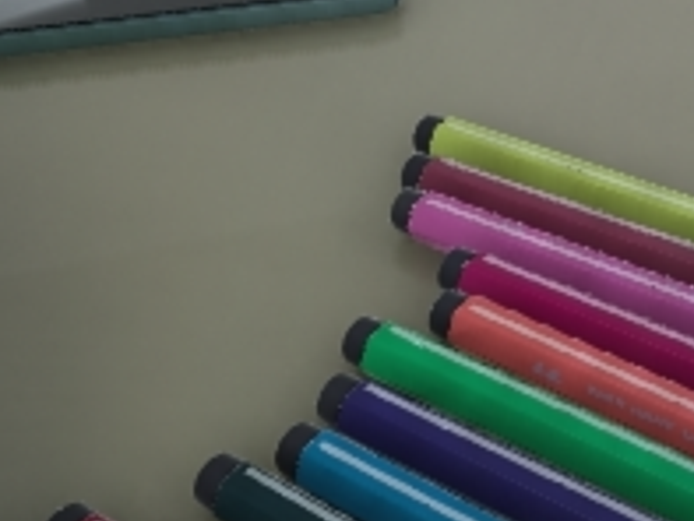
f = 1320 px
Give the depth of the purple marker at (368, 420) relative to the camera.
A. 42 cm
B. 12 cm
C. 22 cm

C

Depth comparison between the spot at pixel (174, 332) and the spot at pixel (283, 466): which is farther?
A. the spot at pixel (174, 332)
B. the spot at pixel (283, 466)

A

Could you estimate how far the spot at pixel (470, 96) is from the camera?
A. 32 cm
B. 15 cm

A

